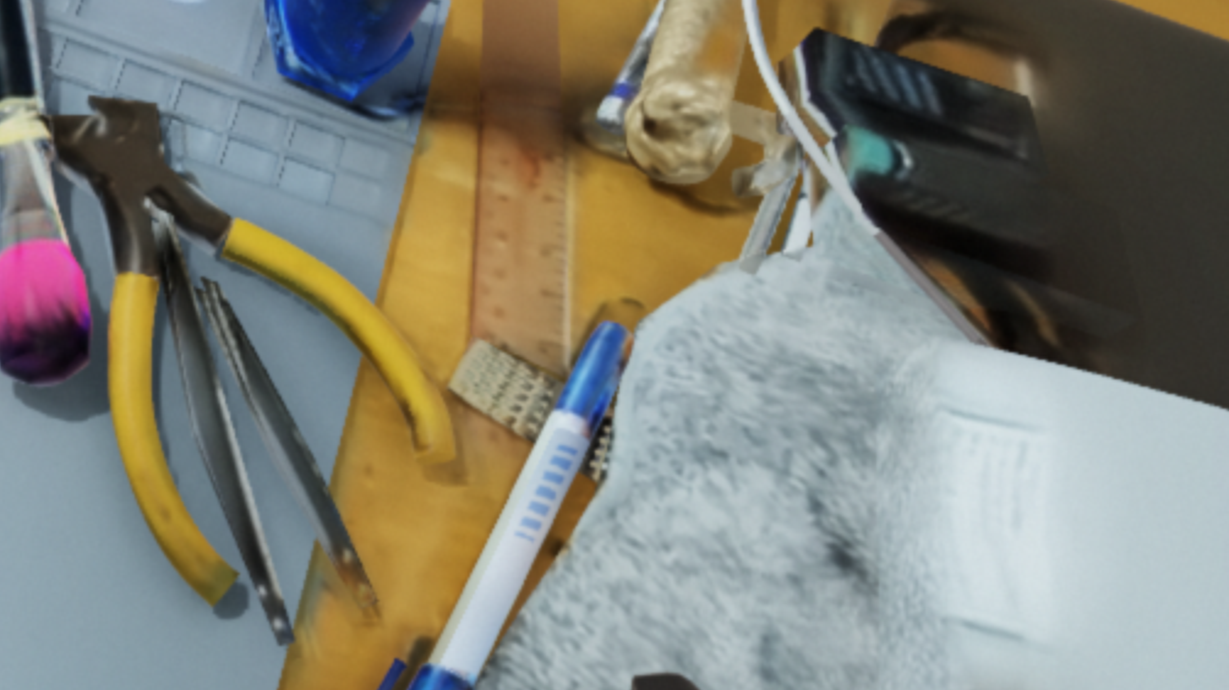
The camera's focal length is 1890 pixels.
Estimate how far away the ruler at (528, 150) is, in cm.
52.7
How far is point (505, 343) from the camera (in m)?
0.48
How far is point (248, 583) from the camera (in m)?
0.44
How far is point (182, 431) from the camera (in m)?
0.45
